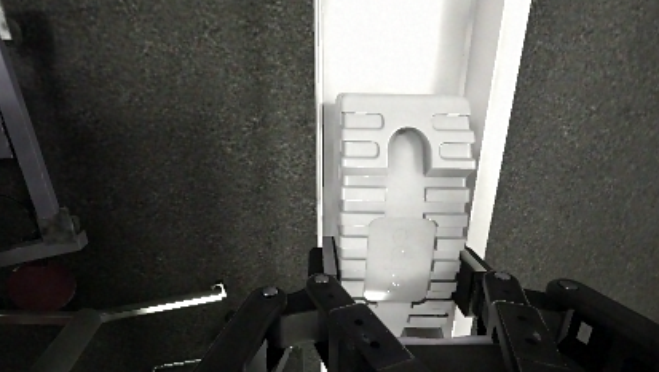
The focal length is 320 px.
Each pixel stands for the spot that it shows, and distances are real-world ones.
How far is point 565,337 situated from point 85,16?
3.093 ft

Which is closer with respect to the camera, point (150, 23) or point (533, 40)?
point (150, 23)

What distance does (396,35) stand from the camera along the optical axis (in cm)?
17.3

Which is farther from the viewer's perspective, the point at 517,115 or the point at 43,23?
the point at 517,115

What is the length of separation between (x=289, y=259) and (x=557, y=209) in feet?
2.955

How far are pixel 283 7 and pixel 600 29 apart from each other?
0.876 metres

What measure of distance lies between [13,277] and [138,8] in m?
0.725

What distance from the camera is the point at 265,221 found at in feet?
2.977

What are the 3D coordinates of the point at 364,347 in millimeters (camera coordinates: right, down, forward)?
(8, 41, 80)

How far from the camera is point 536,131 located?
3.326 feet

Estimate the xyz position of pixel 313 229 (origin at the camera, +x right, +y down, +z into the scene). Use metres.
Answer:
(-0.053, 0.132, 0.946)

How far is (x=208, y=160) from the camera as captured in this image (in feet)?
2.724

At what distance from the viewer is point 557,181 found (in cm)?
108.1

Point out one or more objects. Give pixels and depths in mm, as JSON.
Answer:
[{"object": "grey arched block", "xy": [404, 213], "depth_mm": 135}]

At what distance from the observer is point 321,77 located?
166mm

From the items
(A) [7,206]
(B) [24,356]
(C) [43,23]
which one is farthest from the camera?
(B) [24,356]

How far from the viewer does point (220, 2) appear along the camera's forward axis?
0.747 meters

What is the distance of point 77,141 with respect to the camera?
0.753 m
